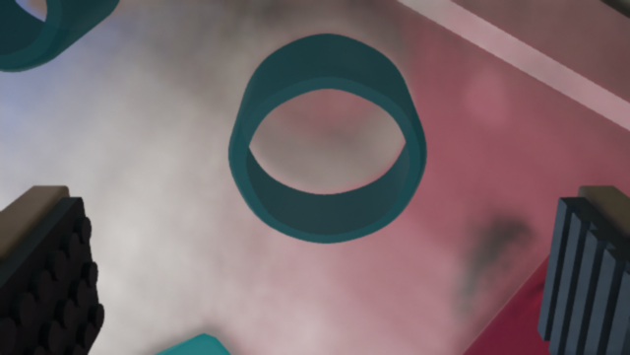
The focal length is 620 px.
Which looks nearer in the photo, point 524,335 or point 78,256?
point 78,256

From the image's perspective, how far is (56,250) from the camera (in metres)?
0.07

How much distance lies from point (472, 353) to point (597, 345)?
85mm

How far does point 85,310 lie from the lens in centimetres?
7.5

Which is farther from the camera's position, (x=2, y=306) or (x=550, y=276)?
(x=550, y=276)

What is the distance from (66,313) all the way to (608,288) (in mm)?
56

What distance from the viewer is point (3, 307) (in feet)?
0.18

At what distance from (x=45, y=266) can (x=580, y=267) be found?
5.8cm

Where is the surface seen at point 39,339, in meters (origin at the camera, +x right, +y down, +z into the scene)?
(-0.028, 0.016, 0.062)

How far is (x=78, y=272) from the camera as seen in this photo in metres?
0.07

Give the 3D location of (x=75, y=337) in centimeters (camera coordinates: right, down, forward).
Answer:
(-2.8, 1.9, 7.2)

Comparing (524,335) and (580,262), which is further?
(524,335)

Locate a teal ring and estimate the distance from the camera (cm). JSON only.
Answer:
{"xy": [279, 207], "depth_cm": 12.6}

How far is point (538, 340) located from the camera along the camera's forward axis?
125 mm

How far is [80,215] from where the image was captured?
0.07 metres

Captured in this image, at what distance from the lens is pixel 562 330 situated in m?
0.07

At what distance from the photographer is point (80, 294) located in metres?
0.07
